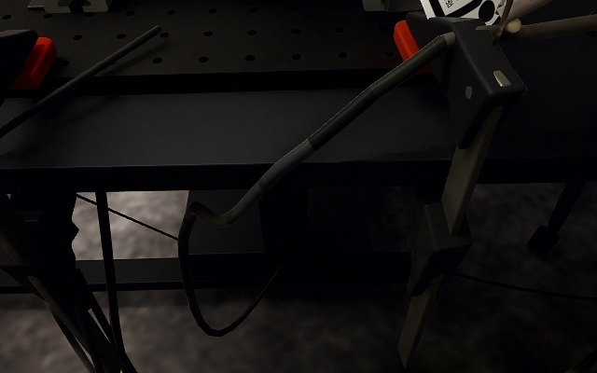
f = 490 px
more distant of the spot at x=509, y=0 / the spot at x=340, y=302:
The spot at x=340, y=302.
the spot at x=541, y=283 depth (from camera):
106.4 cm.
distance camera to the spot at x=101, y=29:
30.0 cm.
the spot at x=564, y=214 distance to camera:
106.1 cm.
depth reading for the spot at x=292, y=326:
101.0 cm.
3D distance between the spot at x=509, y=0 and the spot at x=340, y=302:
91.9 cm.
